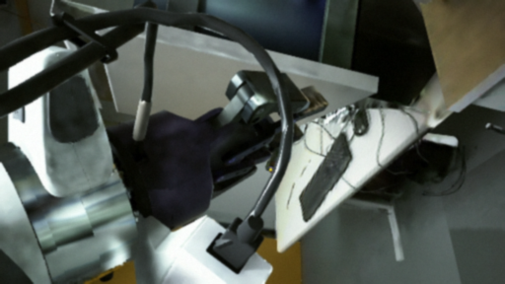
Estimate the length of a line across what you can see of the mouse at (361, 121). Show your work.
Real size ≈ 9.8 cm
Edge pixels: (361, 108), (361, 135)
Size in pixels = 135 − 108 = 27 px
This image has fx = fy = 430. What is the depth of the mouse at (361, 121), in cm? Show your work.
Distance = focal length × real size ÷ size in pixels = 430 × 9.8 ÷ 27 = 156.1 cm
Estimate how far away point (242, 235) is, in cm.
16.0
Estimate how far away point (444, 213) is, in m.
2.085
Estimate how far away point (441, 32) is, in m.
0.911
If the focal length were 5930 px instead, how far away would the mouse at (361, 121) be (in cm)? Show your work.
Distance = focal length × real size ÷ size in pixels = 5930 × 9.8 ÷ 27 = 2152.4 cm
